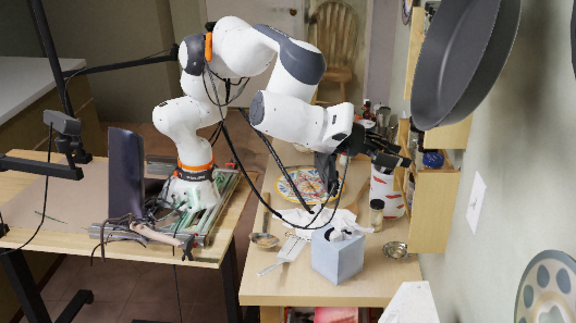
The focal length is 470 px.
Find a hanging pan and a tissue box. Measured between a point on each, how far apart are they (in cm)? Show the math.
Hanging pan: at (477, 57), depth ~ 70.4 cm
Tissue box: at (332, 247), depth ~ 129.8 cm
Difference across the image ~ 39.1 cm
Depth difference = 129.8 - 70.4 = 59.4 cm
Straight-line distance = sqrt(difference across the image**2 + depth difference**2) = sqrt(39.1**2 + 59.4**2) = 71.1 cm
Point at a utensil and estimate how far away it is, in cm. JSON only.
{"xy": [267, 240], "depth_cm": 143.4}
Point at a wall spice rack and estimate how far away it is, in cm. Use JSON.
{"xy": [441, 198], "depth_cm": 109.8}
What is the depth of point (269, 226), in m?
1.592
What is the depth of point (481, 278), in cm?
91.7
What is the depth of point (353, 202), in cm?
171.5
